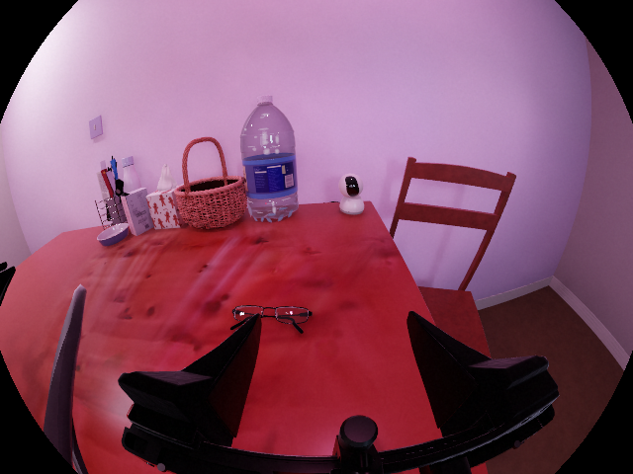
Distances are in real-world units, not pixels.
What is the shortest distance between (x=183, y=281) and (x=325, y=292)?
0.29 metres

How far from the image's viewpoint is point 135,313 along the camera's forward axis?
0.32m

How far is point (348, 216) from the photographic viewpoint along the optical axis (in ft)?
2.24

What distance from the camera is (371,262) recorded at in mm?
463

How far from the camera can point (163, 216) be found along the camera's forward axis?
0.64 meters

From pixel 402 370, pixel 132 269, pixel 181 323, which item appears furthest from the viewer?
pixel 132 269

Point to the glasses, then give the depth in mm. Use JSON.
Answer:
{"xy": [289, 317], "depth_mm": 323}

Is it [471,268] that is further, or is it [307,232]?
[471,268]

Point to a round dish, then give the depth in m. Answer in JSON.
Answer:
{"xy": [123, 233], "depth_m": 0.599}

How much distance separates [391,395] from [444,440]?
197 millimetres

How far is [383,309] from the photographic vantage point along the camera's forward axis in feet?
1.12

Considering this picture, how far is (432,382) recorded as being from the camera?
90mm

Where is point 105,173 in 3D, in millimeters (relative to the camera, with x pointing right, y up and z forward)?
(-854, 258, 635)

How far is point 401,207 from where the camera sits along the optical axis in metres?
0.72

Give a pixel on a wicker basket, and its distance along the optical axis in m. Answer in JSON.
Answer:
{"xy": [212, 197], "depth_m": 0.577}

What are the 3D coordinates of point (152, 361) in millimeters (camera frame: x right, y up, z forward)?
(-235, -179, 240)

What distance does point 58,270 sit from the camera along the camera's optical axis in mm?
423

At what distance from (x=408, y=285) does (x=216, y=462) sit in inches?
15.59

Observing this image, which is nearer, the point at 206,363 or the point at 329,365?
the point at 206,363

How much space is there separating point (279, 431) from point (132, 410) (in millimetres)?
192

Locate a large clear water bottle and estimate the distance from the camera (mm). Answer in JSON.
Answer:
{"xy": [259, 172], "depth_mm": 595}
